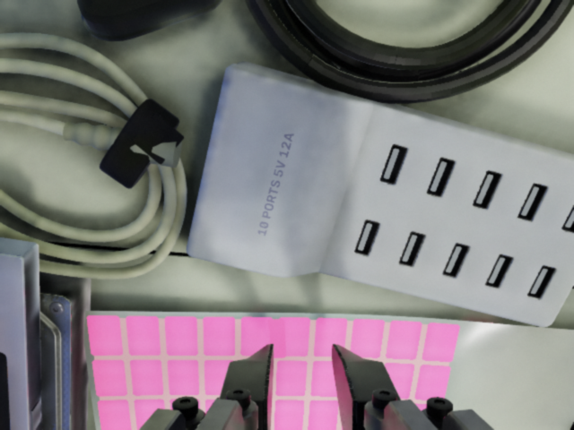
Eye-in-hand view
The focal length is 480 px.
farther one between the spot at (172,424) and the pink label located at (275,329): The pink label located at (275,329)
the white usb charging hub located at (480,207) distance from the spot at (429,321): 59 mm
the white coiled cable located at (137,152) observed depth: 157 mm
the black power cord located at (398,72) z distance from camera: 158 mm
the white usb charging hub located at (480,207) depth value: 159 mm
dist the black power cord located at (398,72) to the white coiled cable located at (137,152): 89 mm
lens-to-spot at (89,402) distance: 216 mm
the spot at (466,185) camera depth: 156 mm
